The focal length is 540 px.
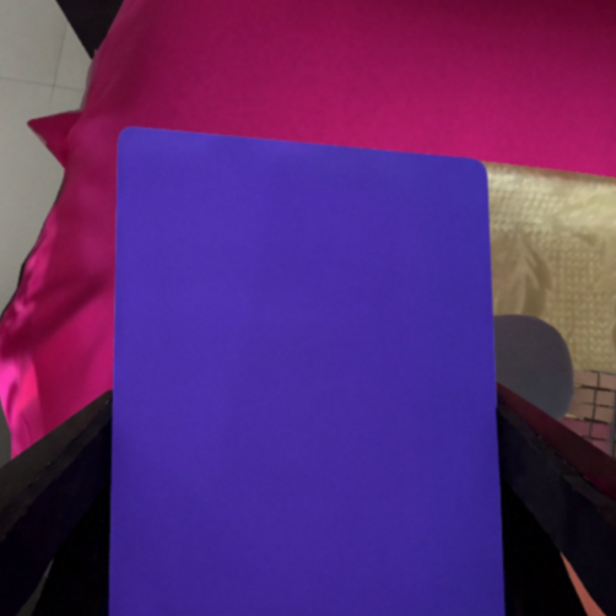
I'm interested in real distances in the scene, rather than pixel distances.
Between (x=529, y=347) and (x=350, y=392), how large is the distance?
194 millimetres

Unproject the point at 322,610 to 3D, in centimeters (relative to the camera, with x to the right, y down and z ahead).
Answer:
(0.2, 4.5, 8.2)

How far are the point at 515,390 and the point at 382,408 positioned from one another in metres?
0.19

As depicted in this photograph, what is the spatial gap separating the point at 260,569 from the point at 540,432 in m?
0.04

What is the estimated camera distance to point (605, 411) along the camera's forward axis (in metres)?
0.28

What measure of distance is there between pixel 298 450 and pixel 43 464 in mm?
36

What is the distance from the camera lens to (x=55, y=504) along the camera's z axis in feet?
0.22

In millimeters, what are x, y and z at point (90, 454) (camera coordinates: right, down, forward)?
(-31, 21, 76)

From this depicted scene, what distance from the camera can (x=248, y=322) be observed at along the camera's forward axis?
0.09 meters

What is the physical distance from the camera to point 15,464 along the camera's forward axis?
70 mm

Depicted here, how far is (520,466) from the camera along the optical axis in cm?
7.7

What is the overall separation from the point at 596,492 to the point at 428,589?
33 mm

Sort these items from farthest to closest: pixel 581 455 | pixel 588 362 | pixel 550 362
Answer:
1. pixel 588 362
2. pixel 550 362
3. pixel 581 455

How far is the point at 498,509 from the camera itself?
0.09 metres

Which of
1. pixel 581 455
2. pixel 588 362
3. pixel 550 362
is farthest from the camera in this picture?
pixel 588 362

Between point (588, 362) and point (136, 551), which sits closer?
point (136, 551)

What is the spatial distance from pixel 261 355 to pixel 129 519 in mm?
32

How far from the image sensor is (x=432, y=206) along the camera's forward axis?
0.09 m

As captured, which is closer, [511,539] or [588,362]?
[511,539]

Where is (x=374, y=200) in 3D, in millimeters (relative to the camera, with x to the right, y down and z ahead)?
(11, -18, 88)

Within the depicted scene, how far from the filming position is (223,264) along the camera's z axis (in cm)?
8.7

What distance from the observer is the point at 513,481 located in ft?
0.26

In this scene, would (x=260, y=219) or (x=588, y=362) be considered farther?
(x=588, y=362)
